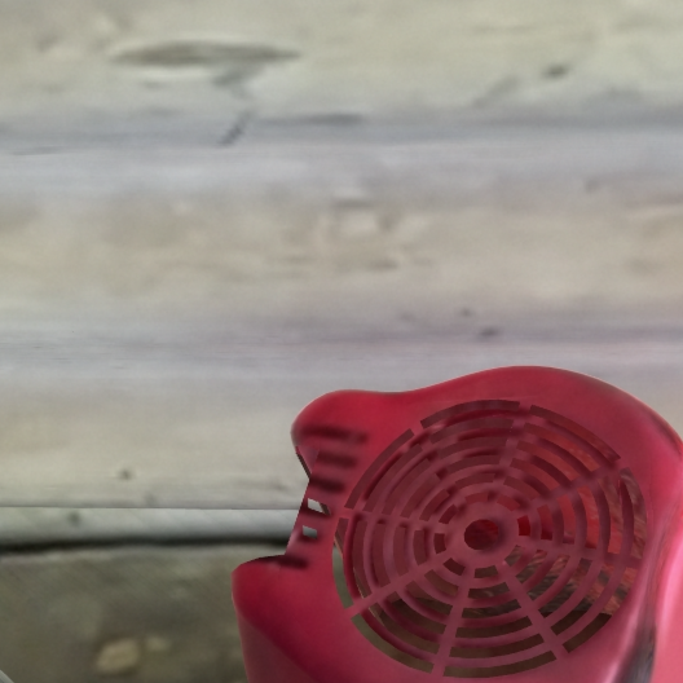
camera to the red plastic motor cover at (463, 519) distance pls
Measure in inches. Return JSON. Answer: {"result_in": 20.9}
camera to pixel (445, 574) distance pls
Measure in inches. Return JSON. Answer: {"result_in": 20.6}
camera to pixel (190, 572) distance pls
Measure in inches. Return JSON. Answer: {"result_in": 26.2}
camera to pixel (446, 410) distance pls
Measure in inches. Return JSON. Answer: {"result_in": 22.1}
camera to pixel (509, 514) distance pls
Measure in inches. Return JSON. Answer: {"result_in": 20.8}
